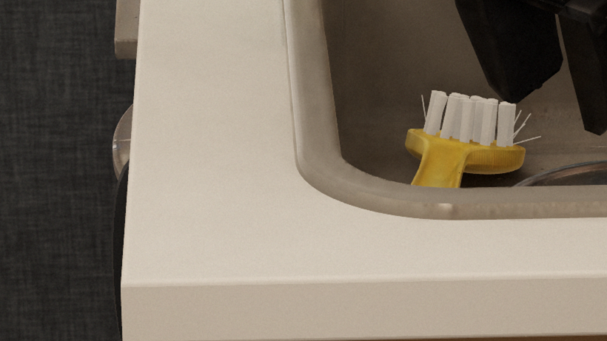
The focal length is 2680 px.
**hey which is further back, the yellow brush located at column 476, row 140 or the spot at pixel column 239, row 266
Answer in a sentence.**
Between the yellow brush located at column 476, row 140 and the spot at pixel column 239, row 266, the one lying at greater depth is the yellow brush located at column 476, row 140.

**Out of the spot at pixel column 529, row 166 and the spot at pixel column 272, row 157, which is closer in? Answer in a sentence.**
Between the spot at pixel column 529, row 166 and the spot at pixel column 272, row 157, the one that comes first in depth is the spot at pixel column 272, row 157.

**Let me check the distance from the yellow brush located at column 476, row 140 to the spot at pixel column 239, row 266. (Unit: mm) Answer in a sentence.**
The actual distance between the yellow brush located at column 476, row 140 and the spot at pixel column 239, row 266 is close to 227 mm.

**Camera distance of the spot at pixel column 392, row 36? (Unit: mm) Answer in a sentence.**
From the look of it, the spot at pixel column 392, row 36 is 943 mm from the camera.

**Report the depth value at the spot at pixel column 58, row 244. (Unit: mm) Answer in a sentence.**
The spot at pixel column 58, row 244 appears at a camera distance of 1485 mm.

